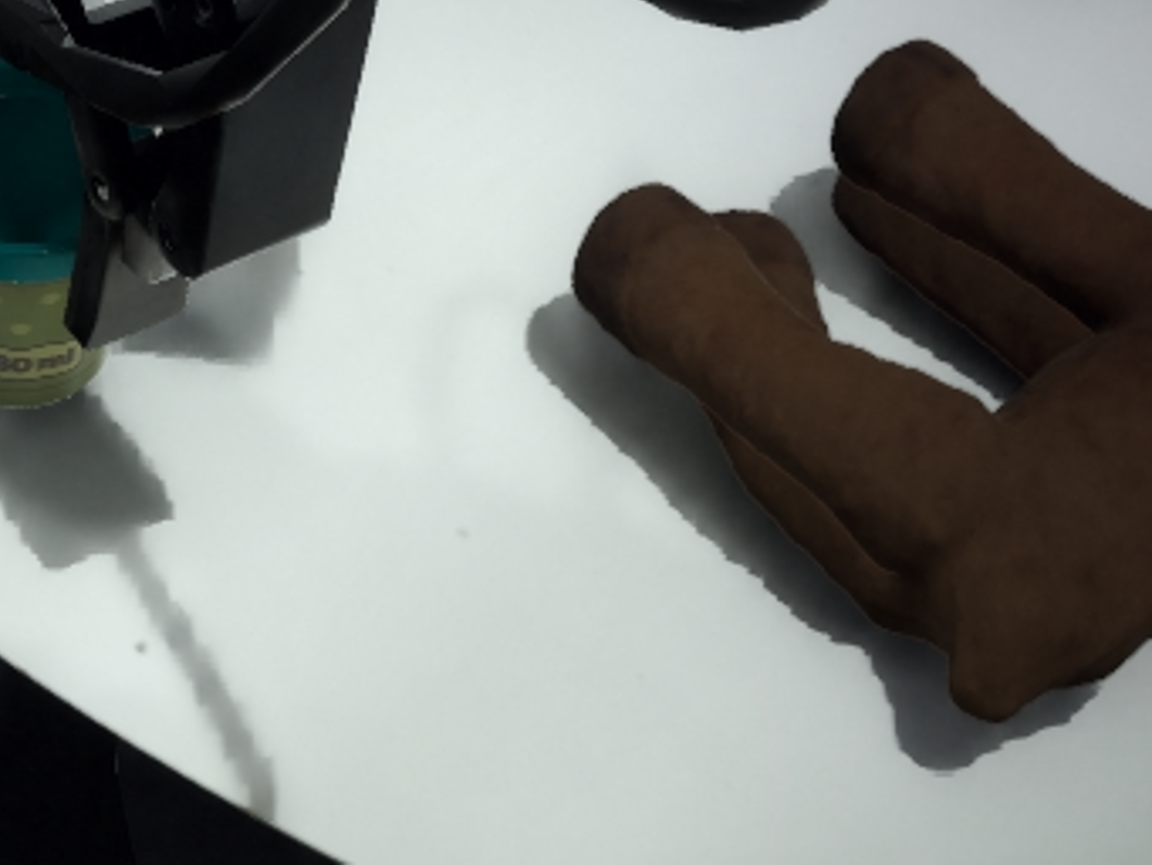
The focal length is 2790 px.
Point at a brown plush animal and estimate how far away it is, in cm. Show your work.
Position in the image: (1042, 511)
Edges: (770, 518), (1132, 196)
Apparent span = √((1132 - 770)² + (518 - 196)²) = 484 px
Actual span ≈ 9.2 cm
Distance from the camera = focal length × actual span / apparent span = 2790 × 9.2 / 484 = 53.0 cm
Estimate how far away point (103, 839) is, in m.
1.298
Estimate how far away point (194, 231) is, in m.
0.428
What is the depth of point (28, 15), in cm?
29.6
